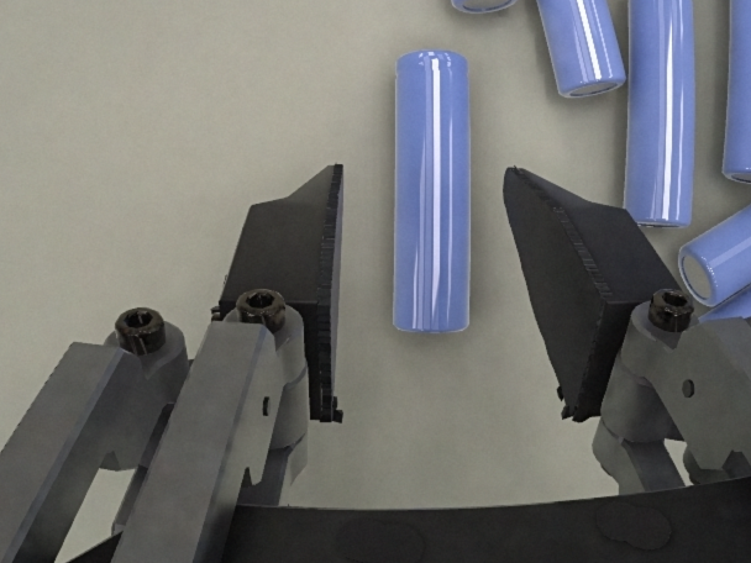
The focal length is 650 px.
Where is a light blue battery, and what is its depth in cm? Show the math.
Position in the image: (431, 242)
Opposite edges: (431, 333), (434, 49)
Size in pixels = √((434 - 431)² + (333 - 49)²) = 284 px
Real size ≈ 6.5 cm
Depth = focal length · real size / size in pixels = 650 · 6.5 / 284 = 14.9 cm
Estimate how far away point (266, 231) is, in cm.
9.2
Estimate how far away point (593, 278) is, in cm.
7.9
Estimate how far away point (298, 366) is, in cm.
7.0
